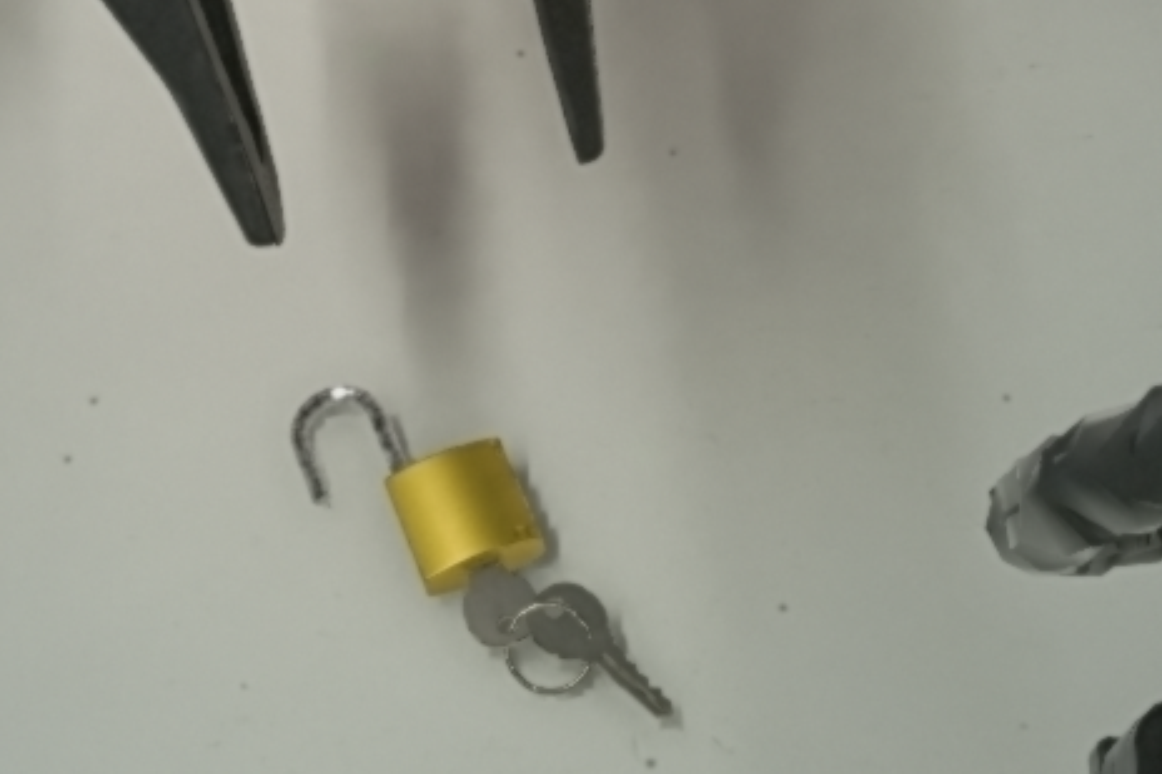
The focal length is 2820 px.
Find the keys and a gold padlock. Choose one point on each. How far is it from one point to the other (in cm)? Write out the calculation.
Keys: pixel (562, 634), depth ≈ 52.7 cm
Gold padlock: pixel (469, 492), depth ≈ 54.3 cm
Gap across the image ≈ 2.9 cm
Depth gap = 54.3 − 52.7 = 1.6 cm
Straight-line distance = √(gap across the image² + depth gap²) = √(2.9² + 1.6²) = 3.3 cm
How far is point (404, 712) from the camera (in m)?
0.526
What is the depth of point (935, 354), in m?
0.574
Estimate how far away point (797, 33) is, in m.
0.632
